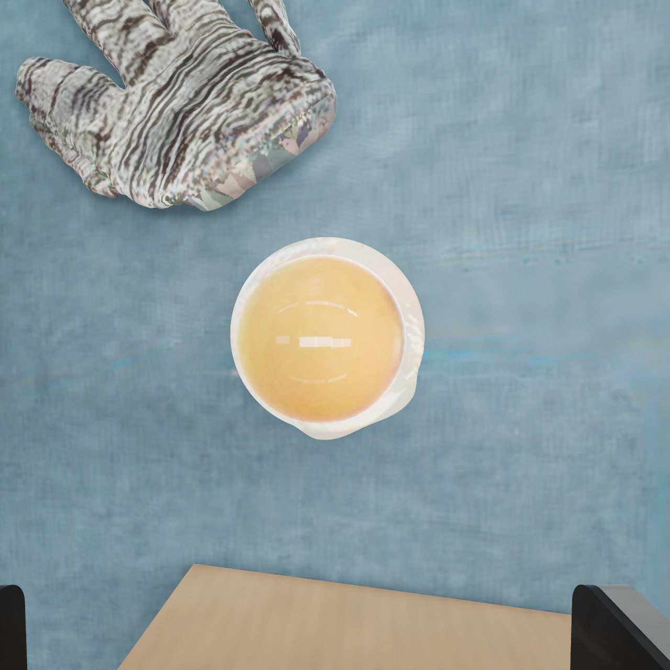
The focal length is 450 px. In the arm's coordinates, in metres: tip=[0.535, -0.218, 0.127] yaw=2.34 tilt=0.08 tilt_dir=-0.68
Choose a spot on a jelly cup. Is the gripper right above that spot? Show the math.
Jelly cup: at (341, 357)
Going straight down, the gripper lands at: (344, 418)
Offset right in the picture ≈ 0.002 m
Offset up in the picture ≈ 0.035 m
Picture right, in the arm's axes = (cos(yaw), sin(yaw)) = (cos(2.34), sin(2.34)) = (-0.696, 0.718)
Picture up, in the arm's axes = (-sin(yaw), cos(yaw)) = (-0.718, -0.696)
Move = offset right · picture right + offset up · picture up = 0.002 · (-0.696, 0.718) + 0.035 · (-0.718, -0.696) = (-0.027, -0.023) m
New position = tip + move = (0.535, -0.218) + (-0.027, -0.023) = (0.508, -0.241) m
Length of the move = √((-0.027)² + (-0.023)²) = 0.035 m
Lined up (within 0.02 m)? 0.035 ≥ 0.02, so no
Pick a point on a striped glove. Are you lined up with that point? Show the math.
Striped glove: at (181, 121)
Going straight down, the gripper lands at: (344, 418)
Offset right in the picture ≈ -0.064 m
Offset up in the picture ≈ 0.128 m
Picture right, in the arm's axes = (cos(yaw), sin(yaw)) = (cos(2.34), sin(2.34)) = (-0.696, 0.718)
Picture up, in the arm's axes = (-sin(yaw), cos(yaw)) = (-0.718, -0.696)
Move = offset right · picture right + offset up · picture up = -0.064 · (-0.696, 0.718) + 0.128 · (-0.718, -0.696) = (-0.047, -0.135) m
New position = tip + move = (0.535, -0.218) + (-0.047, -0.135) = (0.488, -0.353) m
Length of the move = √((-0.047)² + (-0.135)²) = 0.143 m
Lined up (within 0.02 m)? 0.143 ≥ 0.02, so no
